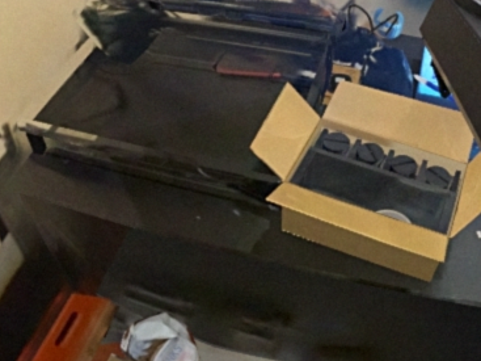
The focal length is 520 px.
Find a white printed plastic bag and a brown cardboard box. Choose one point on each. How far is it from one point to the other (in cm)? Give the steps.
White printed plastic bag: at (161, 338), depth ~ 120.7 cm
Brown cardboard box: at (317, 225), depth ~ 88.5 cm
Offset in the image plane ~ 49.6 cm
Depth offset = 120.7 - 88.5 = 32.2 cm
Total distance = sqrt(offset in the image plane**2 + depth offset**2) = sqrt(49.6**2 + 32.2**2) = 59.1 cm
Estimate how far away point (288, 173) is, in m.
0.861
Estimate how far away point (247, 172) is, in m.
0.931
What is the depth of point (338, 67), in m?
1.254
